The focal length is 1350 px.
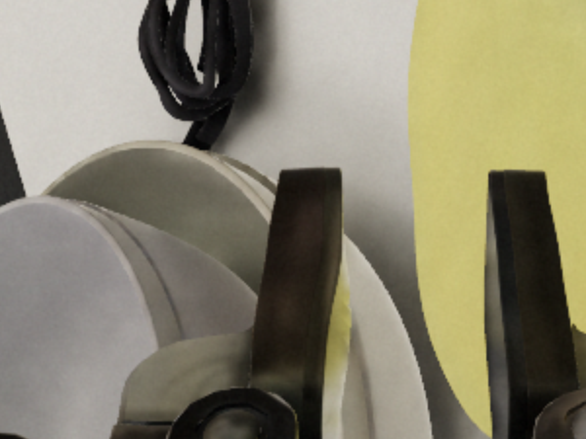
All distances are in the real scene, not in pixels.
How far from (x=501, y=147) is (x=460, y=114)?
20mm

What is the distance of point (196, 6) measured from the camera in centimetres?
53.6

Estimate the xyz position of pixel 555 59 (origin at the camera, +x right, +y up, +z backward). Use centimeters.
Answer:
(4.5, 2.8, -22.9)

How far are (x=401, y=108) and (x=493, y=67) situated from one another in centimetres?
19.0

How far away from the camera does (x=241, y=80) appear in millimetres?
488

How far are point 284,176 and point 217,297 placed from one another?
24.0 centimetres

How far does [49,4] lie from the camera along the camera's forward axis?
0.62 metres

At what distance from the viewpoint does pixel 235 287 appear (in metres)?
0.40

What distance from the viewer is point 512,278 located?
13.3 cm

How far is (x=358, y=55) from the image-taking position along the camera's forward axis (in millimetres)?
460

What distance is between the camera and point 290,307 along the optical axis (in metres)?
0.13

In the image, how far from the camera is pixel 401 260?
429 mm

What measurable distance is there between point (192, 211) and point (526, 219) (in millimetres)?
336

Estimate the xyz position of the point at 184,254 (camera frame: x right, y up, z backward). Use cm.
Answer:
(-3.1, -1.0, -39.8)

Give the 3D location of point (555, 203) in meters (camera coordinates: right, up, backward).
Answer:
(0.045, 0.003, -0.227)

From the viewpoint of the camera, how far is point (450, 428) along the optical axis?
1.319 ft
